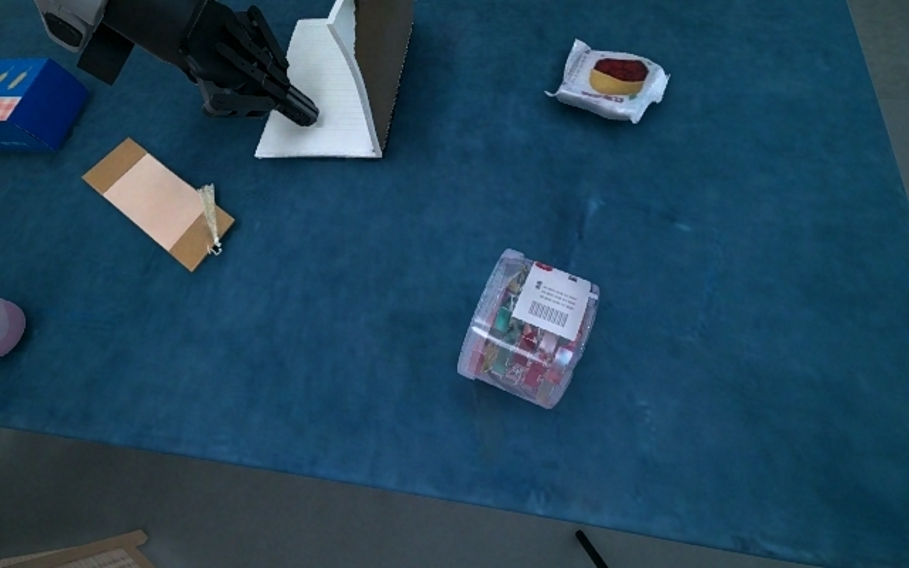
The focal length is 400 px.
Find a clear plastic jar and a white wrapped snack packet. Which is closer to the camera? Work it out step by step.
Clear plastic jar: at (529, 328), depth: about 24.8 cm
White wrapped snack packet: at (638, 81), depth: about 39.7 cm
Depths: 24.8 < 39.7
Answer: clear plastic jar
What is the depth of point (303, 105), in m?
0.41
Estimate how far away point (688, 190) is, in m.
0.38
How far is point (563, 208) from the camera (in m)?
0.38
